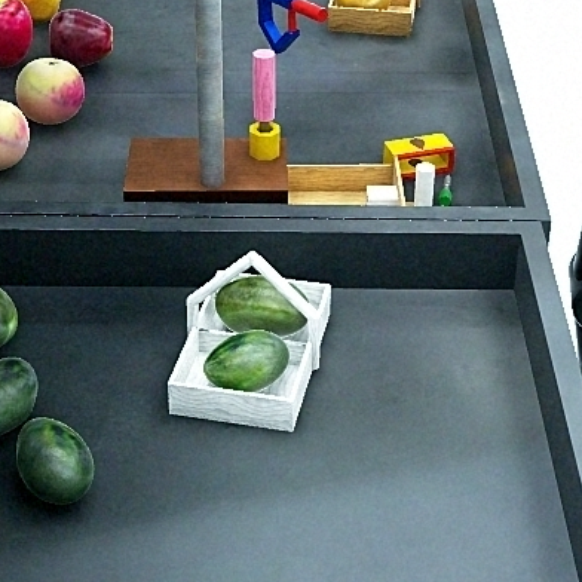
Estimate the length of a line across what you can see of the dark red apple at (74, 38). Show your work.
Real span ≈ 8.1 cm
Edges: (49, 38), (112, 38)
Span in pixels = 112 − 49 = 63 px
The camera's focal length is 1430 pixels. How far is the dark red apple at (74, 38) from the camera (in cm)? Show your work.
Distance = focal length × real span / span in pixels = 1430 × 8.1 / 63 = 183.9 cm
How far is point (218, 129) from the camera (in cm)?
146.3
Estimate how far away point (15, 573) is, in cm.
114.9
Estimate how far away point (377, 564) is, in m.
1.164
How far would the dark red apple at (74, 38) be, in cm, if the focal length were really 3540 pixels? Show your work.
Distance = focal length × real span / span in pixels = 3540 × 8.1 / 63 = 455.1 cm
